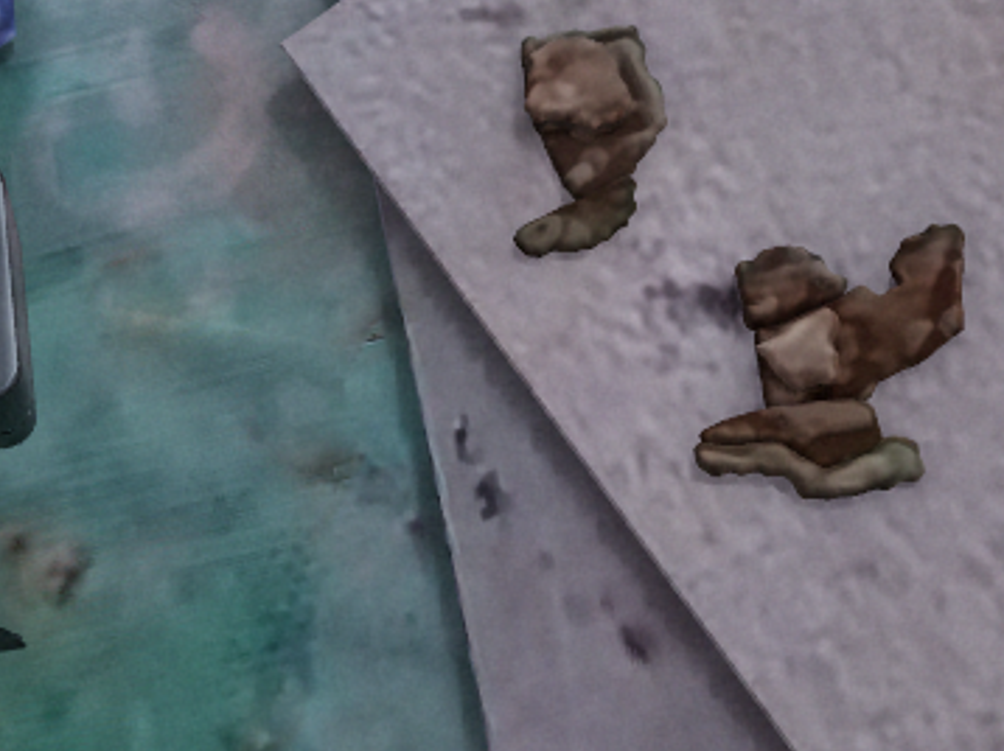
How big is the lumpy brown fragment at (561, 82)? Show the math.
Physical span ~ 2.6 cm
Endpoints: (527, 82), (624, 82)
Span in the image = 624 - 527 = 97 px
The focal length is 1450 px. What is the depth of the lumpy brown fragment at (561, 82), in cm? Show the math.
Distance from the camera = focal length * physical span / span in the image = 1450 * 2.6 / 97 = 38.9 cm
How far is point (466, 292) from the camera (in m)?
0.378
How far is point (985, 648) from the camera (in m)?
0.331
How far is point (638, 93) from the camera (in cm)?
38.1
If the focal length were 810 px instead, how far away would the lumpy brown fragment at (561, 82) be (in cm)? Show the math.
Distance from the camera = focal length * physical span / span in the image = 810 * 2.6 / 97 = 21.7 cm
